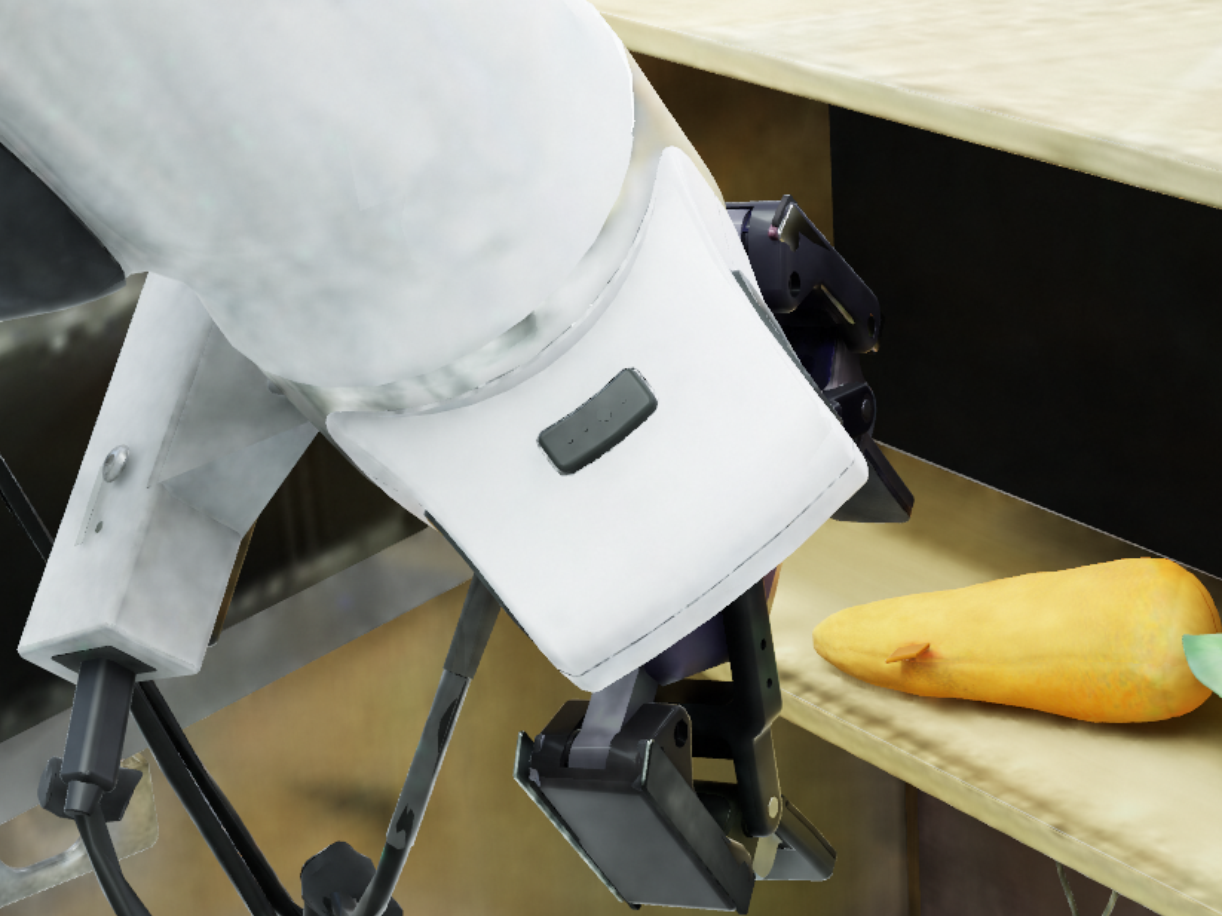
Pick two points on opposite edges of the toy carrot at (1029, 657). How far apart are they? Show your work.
Real span ≈ 3.5 cm
Endpoints: (1025, 574), (1032, 707)
Apparent span = √((1032 - 1025)² + (707 - 574)²) = 133 px
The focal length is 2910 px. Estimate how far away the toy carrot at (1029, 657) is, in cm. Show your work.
Depth = focal length × real span / apparent span = 2910 × 3.5 / 133 = 76.6 cm
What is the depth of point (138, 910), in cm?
55.5
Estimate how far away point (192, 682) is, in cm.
78.3
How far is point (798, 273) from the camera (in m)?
0.628
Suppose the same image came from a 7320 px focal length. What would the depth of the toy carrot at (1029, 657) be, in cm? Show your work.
Depth = focal length × real span / apparent span = 7320 × 3.5 / 133 = 192.6 cm
